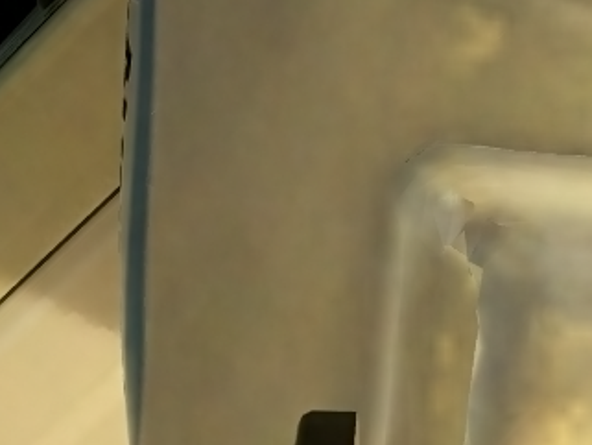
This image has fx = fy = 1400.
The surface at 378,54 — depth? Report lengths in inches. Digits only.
8.2
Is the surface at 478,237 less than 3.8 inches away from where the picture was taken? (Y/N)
N.
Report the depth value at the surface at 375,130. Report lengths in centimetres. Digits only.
21.1
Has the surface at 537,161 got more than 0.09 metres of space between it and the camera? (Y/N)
Y.
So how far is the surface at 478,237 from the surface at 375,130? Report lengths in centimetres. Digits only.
4.1
